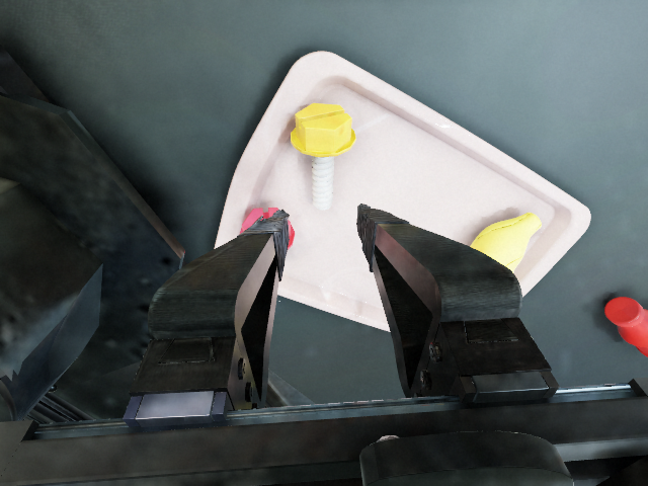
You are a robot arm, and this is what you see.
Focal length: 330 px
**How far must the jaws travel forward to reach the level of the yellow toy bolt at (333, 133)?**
2.9 centimeters

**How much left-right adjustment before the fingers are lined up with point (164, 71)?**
Left by 7.6 centimeters

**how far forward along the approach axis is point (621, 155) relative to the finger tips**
6.0 centimeters

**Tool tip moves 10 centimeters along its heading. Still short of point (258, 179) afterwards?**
No

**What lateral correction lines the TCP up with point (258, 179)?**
Left by 3.4 centimeters

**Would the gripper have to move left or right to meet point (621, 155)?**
Right

